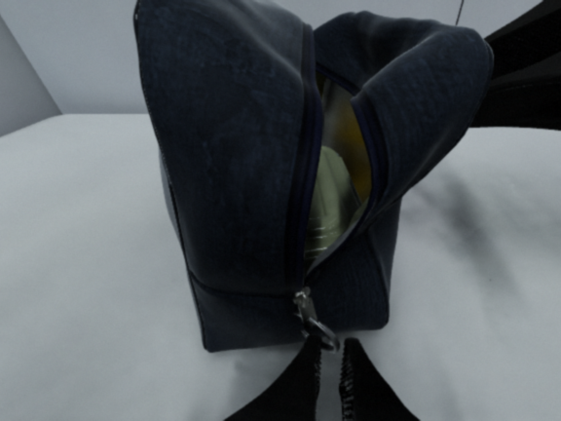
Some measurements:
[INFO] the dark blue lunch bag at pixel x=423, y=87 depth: 2.7 in
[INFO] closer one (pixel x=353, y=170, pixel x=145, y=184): Pixel x=353, y=170
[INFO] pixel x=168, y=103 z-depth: 2.7 in
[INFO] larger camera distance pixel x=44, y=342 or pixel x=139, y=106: Pixel x=139, y=106
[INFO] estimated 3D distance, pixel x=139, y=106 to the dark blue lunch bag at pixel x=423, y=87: 24.7 in
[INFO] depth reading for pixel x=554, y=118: 3.8 in
